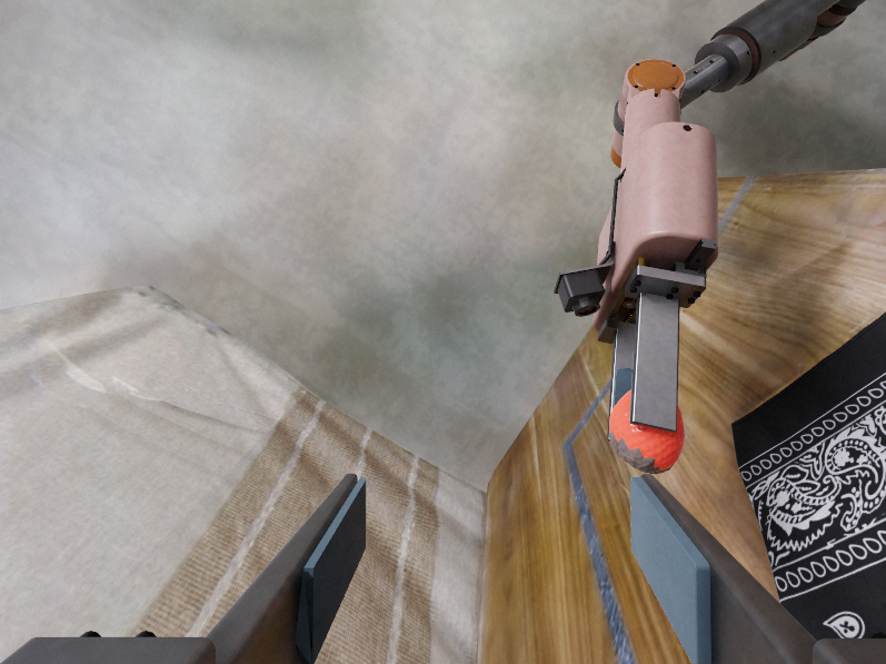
Operator: Compute the x-y correction (gripper frame, no approach) needed to point the gripper at the surface at (624, 653). In cm, please. A rough figure will do.
Robot: 11 right, then 25 down
Operator: Compute the distance along the gripper's forward axis from the finger tips to the surface at (624, 653). In cm, please. A rough figure will do.
Robot: 26
Operator: Fingertips to the surface at (759, 544): how far (cm)? A rough figure will do.
Robot: 31
